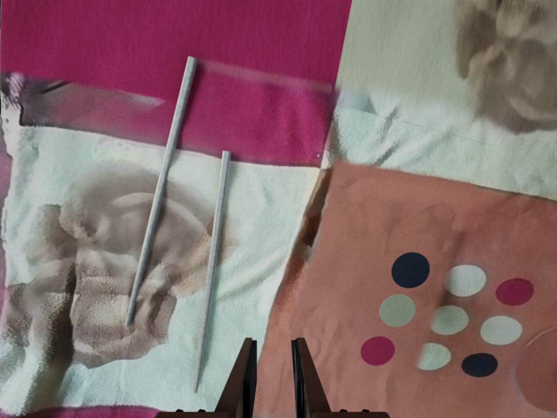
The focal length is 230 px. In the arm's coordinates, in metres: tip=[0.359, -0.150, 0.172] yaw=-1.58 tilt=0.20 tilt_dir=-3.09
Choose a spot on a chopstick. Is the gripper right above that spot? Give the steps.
Chopstick: pixel (200, 351)
Spot straight below the gripper: (275, 289)
Offset right in the picture ≈ -0.073 m
Offset up in the picture ≈ -0.063 m
Picture right, in the arm's axes = (cos(yaw), sin(yaw)) = (cos(-1.58), sin(-1.58)) = (-0.009, -1.000)
Picture up, in the arm's axes = (-sin(yaw), cos(yaw)) = (1.000, -0.009)
Move = offset right * picture right + offset up * picture up = -0.073 * (-0.009, -1.000) + (-0.063) * (1.000, -0.009) = (-0.062, 0.074) m
Goal = tip + move = (0.359, -0.150) + (-0.062, 0.074) = (0.297, -0.076) m
Length of the move = sqrt((-0.062)^2 + 0.074^2) = 0.097 m
Lined up (within 0.02 m)? 0.097 >= 0.02, so no
